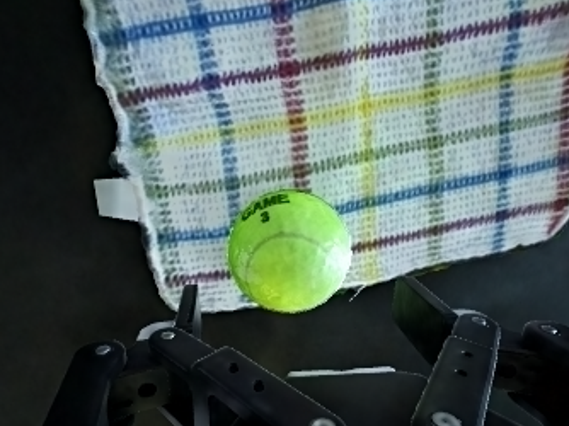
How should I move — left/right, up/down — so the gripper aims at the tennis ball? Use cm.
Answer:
0.3 centimetres to the left and 2.4 centimetres up.
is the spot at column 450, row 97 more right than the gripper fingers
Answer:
Yes.
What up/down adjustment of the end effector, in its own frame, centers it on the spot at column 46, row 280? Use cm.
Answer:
For the arm to point straight at the spot at column 46, row 280, its up/down shift in the tool frame is 2.4 centimetres down.
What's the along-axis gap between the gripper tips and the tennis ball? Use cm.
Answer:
Still 1.0 centimetres.
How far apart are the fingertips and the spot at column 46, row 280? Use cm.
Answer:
16.8 centimetres away.
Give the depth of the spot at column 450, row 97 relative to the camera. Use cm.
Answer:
Looks like 21.6 centimetres.
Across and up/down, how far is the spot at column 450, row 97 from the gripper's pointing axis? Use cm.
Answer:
Go 10.5 centimetres to the right and 8.8 centimetres up.
